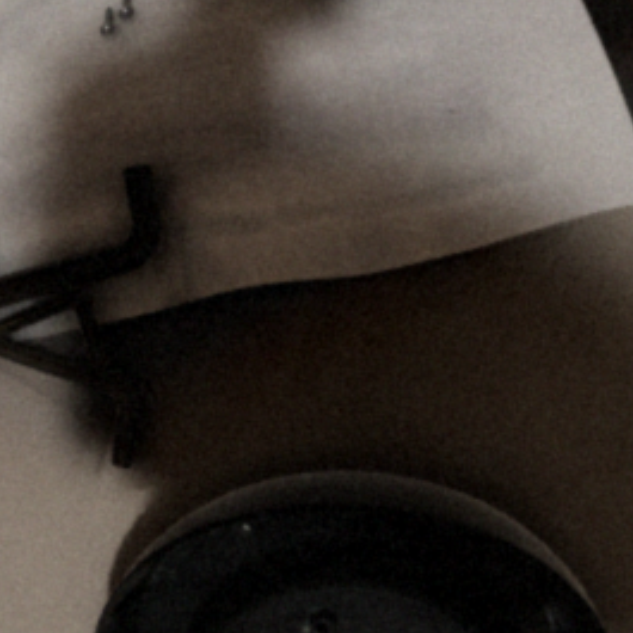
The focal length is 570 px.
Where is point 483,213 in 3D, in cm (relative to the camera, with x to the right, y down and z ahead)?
(4.5, -2.8, 14.7)

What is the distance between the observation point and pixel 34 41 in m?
0.163

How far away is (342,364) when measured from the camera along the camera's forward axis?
0.154 meters

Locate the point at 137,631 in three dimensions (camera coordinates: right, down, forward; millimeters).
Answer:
(-62, 103, 162)

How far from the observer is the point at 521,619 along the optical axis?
0.483ft

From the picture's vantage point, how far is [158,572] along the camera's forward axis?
160 mm

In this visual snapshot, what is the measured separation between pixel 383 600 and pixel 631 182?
5.44 inches

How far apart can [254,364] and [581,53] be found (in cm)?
13.1

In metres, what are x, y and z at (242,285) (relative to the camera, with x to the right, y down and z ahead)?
(-0.020, -0.008, 0.156)

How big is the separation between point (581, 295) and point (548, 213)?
0.081ft

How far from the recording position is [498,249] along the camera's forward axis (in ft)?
0.483

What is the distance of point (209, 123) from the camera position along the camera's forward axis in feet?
0.509

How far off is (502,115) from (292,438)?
10.8 centimetres

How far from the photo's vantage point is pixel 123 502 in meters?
0.164

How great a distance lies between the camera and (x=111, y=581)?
166 millimetres

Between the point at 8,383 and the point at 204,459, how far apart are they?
0.234ft

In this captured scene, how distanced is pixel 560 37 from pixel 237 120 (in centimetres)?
9.8

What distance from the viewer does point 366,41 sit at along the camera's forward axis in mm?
149
